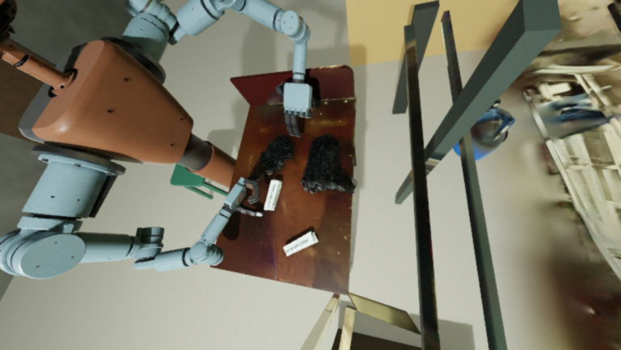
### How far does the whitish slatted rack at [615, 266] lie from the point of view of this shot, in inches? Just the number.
38.5

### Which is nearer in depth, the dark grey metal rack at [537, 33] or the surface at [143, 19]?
dark grey metal rack at [537, 33]

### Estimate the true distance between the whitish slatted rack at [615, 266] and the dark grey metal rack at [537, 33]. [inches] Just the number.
61.9

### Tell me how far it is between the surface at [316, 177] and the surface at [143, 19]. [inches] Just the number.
30.9

